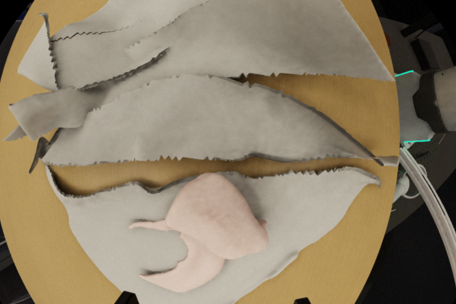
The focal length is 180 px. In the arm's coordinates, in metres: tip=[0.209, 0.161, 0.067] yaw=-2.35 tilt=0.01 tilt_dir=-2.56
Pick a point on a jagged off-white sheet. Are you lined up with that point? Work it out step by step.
Jagged off-white sheet: pixel (170, 44)
Spot straight below the gripper: (218, 246)
Gap right in the picture ≈ -0.048 m
Gap up in the picture ≈ 0.197 m
Picture right, in the arm's axes = (cos(yaw), sin(yaw)) = (cos(-2.35), sin(-2.35)) = (-0.703, -0.711)
Picture up, in the arm's axes = (-sin(yaw), cos(yaw)) = (0.711, -0.703)
Move = gap right · picture right + gap up · picture up = -0.048 · (-0.703, -0.711) + 0.197 · (0.711, -0.703) = (0.174, -0.104) m
Target = tip + move = (0.209, 0.161) + (0.174, -0.104) = (0.383, 0.057) m
Distance to move = √(0.174² + (-0.104)²) = 0.203 m
Lined up (within 0.02 m)? 0.203 ≥ 0.02, so no
